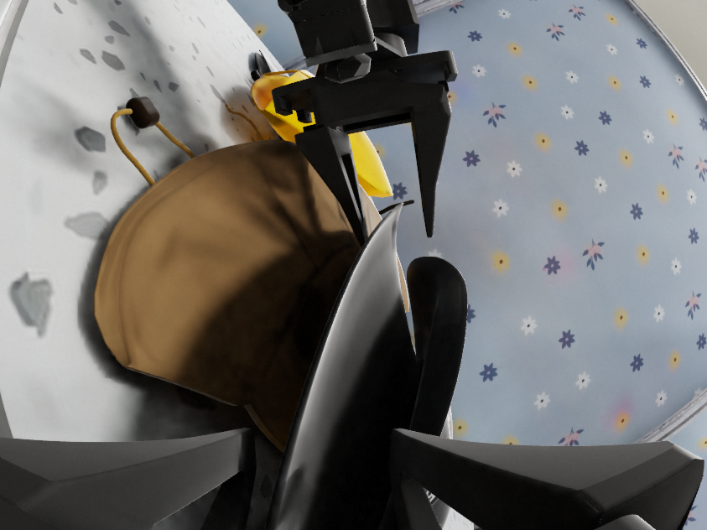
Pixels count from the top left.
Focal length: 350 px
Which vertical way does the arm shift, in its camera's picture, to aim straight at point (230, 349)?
up

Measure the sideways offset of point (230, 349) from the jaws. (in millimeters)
left 36

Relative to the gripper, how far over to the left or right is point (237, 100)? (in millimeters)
left 91

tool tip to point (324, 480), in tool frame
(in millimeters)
right 0, down 21 and forward 14

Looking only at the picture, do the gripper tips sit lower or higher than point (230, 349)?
lower

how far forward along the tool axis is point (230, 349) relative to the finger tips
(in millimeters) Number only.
40

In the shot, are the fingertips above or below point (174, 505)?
above

